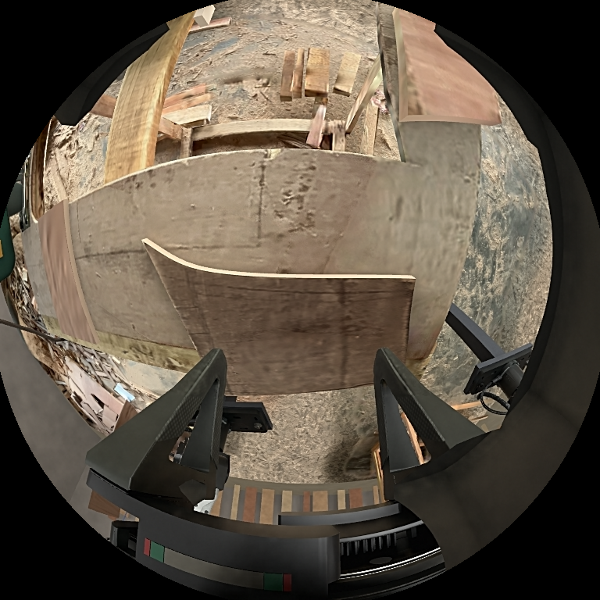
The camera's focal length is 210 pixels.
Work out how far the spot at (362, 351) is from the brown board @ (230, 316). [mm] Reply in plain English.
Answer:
Approximately 127mm.
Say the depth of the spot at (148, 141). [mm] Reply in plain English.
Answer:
Roughly 143mm from the viewpoint.
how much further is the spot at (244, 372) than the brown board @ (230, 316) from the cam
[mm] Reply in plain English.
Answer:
By about 28mm.
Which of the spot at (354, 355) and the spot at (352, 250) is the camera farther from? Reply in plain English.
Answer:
The spot at (354, 355) lies farther out.
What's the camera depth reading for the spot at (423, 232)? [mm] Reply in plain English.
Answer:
Roughly 154mm.
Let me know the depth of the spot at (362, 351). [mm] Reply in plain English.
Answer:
Estimated at 195mm.
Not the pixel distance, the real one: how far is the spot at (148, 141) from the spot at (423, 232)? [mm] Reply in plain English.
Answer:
About 295mm.
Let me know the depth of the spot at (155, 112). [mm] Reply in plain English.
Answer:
The spot at (155, 112) sits about 128mm away.
